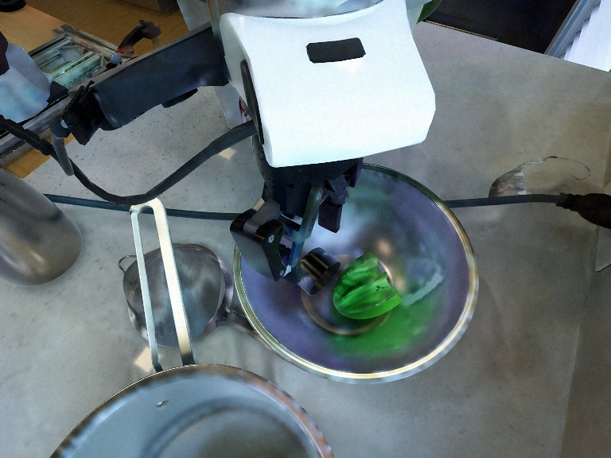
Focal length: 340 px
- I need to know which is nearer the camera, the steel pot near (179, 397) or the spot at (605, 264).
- the steel pot near (179, 397)
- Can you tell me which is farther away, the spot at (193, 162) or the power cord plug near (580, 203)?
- the power cord plug near (580, 203)
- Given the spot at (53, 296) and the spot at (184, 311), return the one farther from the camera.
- the spot at (53, 296)
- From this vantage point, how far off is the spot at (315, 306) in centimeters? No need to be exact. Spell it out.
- thirty-three centimetres
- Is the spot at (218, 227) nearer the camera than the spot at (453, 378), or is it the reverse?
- the spot at (453, 378)
